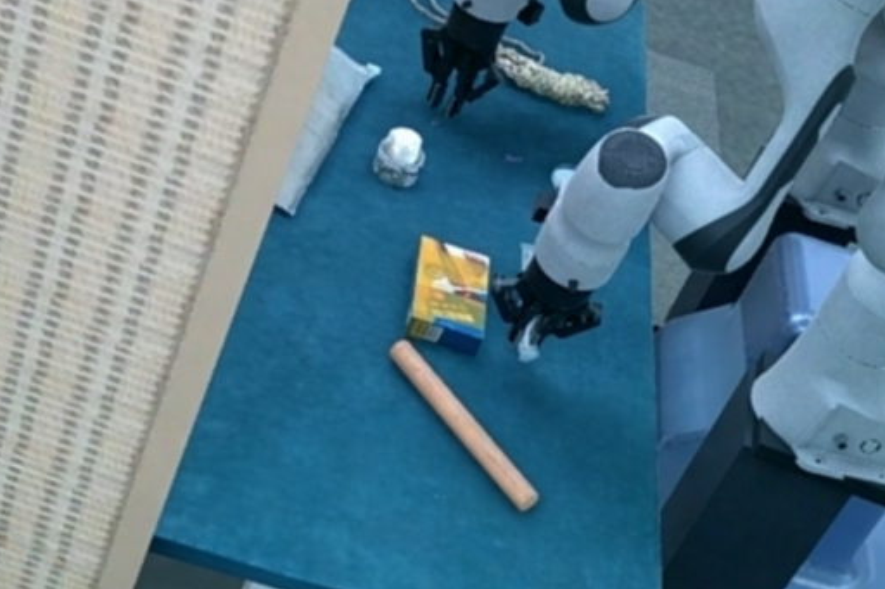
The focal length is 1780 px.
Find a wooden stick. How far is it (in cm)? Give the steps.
Position in the image: (510, 479)
Endpoints: (395, 345), (532, 506)
Span in pixels = √((532 − 395)² + (506 − 345)²) = 211 px
Actual span ≈ 24.1 cm
Depth = focal length × actual span ÷ span in pixels = 1780 × 24.1 ÷ 211 = 203.3 cm
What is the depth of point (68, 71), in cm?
134.5
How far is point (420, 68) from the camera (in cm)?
245.4
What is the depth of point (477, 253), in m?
2.137
